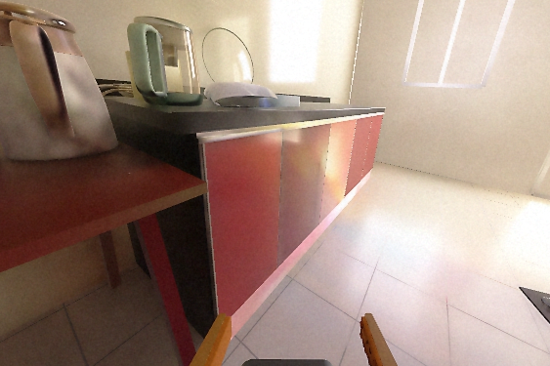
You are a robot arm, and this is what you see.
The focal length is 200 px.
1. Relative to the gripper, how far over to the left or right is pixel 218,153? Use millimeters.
187 mm to the left
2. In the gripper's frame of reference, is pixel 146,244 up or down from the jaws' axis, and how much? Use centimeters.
10.8 cm down
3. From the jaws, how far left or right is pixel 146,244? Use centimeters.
31.4 cm to the left
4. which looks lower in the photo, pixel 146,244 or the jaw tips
the jaw tips
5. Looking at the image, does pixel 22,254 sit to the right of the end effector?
nope
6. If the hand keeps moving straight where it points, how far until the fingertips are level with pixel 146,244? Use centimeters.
28.0 cm
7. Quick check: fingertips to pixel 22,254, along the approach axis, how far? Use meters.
0.063 m
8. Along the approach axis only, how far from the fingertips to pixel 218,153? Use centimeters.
34.9 cm
